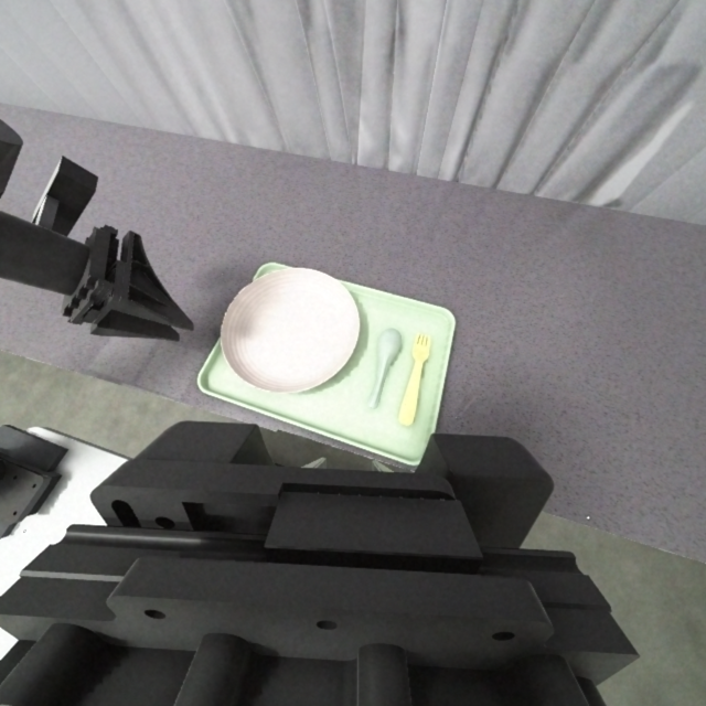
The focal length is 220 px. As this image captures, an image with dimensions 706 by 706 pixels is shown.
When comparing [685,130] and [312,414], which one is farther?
[685,130]

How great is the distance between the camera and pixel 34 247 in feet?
0.641

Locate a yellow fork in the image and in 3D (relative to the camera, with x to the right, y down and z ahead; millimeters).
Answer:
(410, 400), at (87, 72, 335)

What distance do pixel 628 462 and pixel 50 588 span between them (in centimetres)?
53.5

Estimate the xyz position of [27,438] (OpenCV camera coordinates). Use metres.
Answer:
(-0.603, 0.158, 0.412)

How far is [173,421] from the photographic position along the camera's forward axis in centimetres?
114.8

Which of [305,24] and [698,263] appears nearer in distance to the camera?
[305,24]

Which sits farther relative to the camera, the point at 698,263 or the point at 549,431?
the point at 698,263

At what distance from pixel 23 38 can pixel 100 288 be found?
0.872m

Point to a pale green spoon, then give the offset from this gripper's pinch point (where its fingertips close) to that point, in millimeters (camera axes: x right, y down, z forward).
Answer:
[387,350], offset (57, -79, 202)

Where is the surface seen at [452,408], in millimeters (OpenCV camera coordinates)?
(154, 86, 345)

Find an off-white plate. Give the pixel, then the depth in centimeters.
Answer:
[277,330], 38.3 centimeters

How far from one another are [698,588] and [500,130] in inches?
73.24

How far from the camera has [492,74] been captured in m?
0.391

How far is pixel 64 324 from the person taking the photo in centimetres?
39.8

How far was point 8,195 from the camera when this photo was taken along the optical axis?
511 millimetres

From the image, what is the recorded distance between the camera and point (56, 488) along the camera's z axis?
0.395m

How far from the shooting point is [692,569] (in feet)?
3.065

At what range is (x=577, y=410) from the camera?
34.3 centimetres

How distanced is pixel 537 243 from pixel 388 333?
1.250 feet
